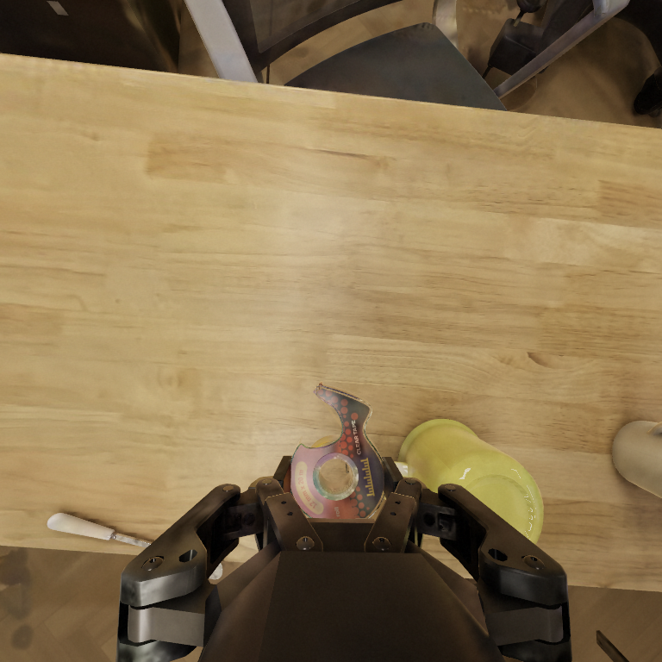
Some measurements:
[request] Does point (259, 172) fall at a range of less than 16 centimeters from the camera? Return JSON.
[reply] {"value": false}
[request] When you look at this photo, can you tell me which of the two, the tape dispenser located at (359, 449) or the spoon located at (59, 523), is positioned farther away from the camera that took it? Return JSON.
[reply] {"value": "spoon"}
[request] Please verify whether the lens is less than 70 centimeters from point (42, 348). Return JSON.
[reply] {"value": true}
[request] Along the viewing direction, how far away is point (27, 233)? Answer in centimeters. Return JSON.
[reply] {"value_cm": 28.0}
